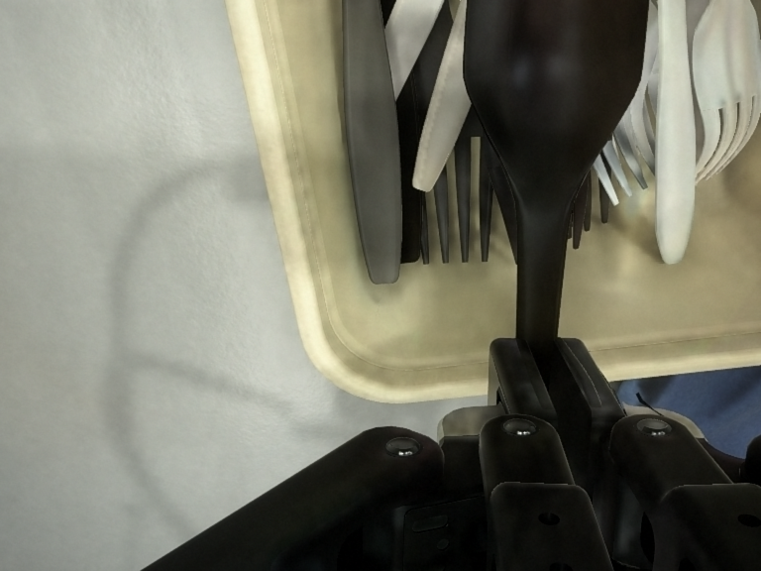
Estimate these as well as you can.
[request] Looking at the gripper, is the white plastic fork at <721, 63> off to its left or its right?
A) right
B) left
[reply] A
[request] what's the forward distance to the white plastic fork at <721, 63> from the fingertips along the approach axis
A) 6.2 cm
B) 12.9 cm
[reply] A
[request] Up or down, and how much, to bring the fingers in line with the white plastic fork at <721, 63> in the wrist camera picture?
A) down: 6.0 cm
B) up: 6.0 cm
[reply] B
